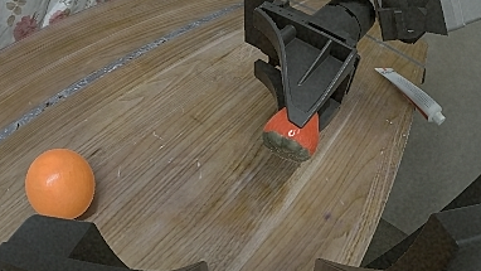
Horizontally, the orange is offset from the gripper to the left.
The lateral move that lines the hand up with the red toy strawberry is 10 mm right.
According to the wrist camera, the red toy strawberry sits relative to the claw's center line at 46 mm up.
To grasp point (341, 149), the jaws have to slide right.
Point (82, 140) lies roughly 298 mm from the fingertips.
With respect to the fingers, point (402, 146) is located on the right.
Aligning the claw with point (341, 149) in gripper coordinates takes 123 mm right and 55 mm down.
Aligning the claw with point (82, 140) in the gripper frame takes 228 mm left and 19 mm down.
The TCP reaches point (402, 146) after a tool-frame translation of 240 mm right, 65 mm down and 278 mm forward.
